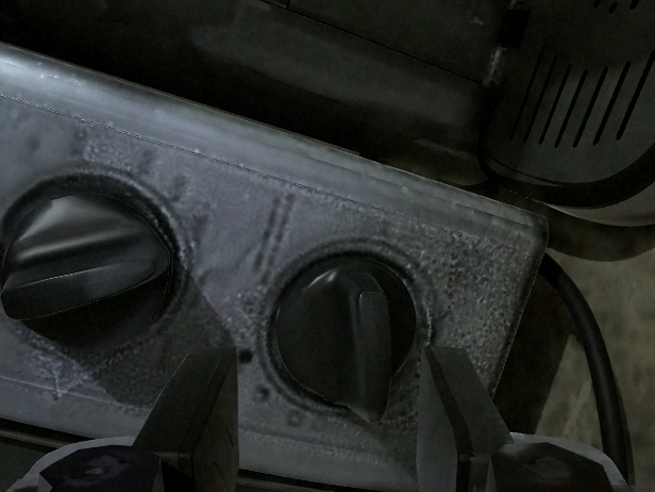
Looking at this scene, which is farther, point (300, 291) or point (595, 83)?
point (595, 83)

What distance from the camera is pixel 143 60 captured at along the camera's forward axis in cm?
22.0

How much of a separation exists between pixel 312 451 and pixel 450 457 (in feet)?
0.311

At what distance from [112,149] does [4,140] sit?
0.022 metres

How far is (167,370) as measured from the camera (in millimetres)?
164

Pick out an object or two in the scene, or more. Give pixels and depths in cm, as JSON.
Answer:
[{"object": "coffee maker drip plate", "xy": [586, 45], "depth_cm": 20.7}]

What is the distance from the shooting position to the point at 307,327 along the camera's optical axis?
0.163 meters

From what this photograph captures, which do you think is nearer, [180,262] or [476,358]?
[180,262]

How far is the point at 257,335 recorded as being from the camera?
0.166 metres

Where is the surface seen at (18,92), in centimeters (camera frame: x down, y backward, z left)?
(-3.2, -15.0, 6.4)

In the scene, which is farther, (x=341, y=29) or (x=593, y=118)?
(x=341, y=29)

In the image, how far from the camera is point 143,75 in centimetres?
22.9

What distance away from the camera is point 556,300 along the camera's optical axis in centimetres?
22.3

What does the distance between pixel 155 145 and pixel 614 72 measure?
0.122 metres

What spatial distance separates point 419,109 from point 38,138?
132 mm

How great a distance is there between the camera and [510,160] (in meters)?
0.227

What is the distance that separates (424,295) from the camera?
17.5 centimetres

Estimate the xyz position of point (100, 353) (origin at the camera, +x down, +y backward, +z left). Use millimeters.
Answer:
(24, -160, 50)
